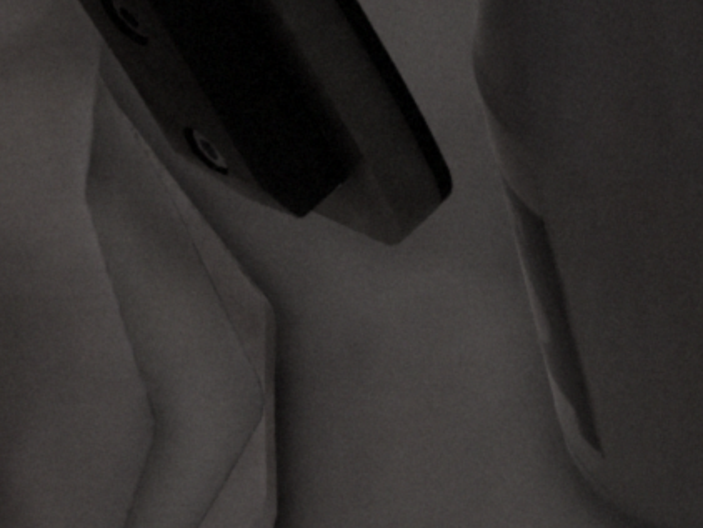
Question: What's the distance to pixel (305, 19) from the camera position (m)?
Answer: 0.259

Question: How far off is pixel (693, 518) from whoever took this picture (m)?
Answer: 0.307

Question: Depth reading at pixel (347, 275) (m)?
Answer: 0.345

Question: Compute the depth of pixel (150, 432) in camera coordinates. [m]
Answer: 0.324

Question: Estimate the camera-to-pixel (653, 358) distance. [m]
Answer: 0.292

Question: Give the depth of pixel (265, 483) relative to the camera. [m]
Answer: 0.320

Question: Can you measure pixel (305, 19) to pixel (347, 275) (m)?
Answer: 0.089

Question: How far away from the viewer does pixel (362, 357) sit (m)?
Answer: 0.337

